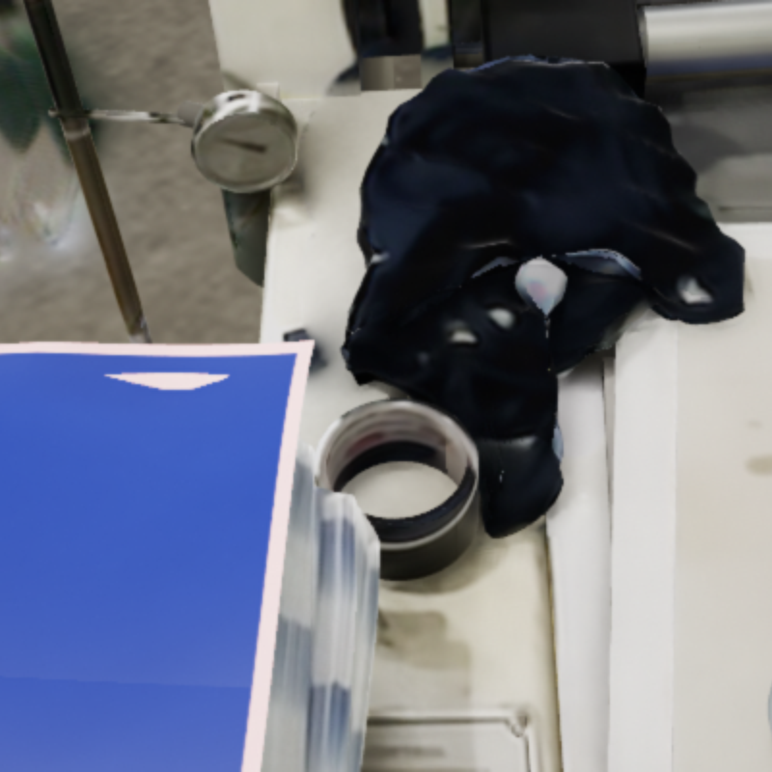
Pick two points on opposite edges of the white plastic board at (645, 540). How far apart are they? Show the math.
Physical size: about 3.2 cm
Endpoints: (611, 540), (675, 540)
Apparent size = 675 - 611 = 64 px
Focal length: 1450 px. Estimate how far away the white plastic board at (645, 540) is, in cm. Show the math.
Distance = focal length * physical size / apparent size = 1450 * 3.2 / 64 = 72.5 cm
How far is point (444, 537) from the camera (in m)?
0.75
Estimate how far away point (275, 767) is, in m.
0.56
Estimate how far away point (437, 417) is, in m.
0.78
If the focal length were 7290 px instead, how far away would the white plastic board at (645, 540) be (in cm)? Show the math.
Distance = focal length * physical size / apparent size = 7290 * 3.2 / 64 = 364.5 cm
